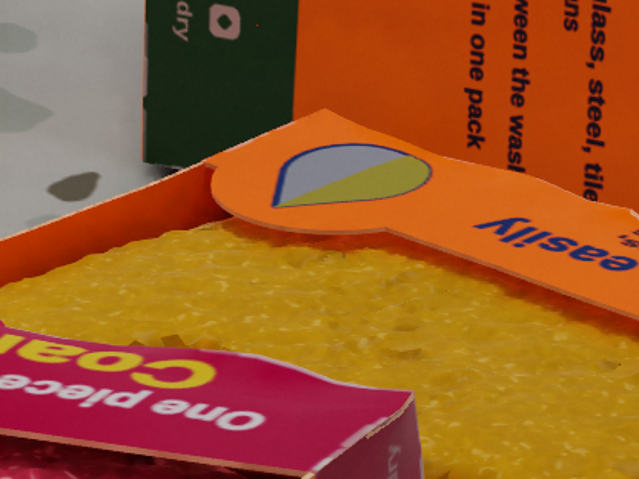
**distance from camera to the spot at (215, 441)?**
about 353 mm

**What's the distance from my viewpoint to the spot at (596, 286)?**
about 486 mm

**Say how much deeper the spot at (29, 69) sits than the spot at (306, 473).**
about 319 mm

**Could you check if the spot at (347, 264) is closer to the camera than 200 mm?**
no

**Depth reading at the spot at (237, 429)?**
about 355 mm

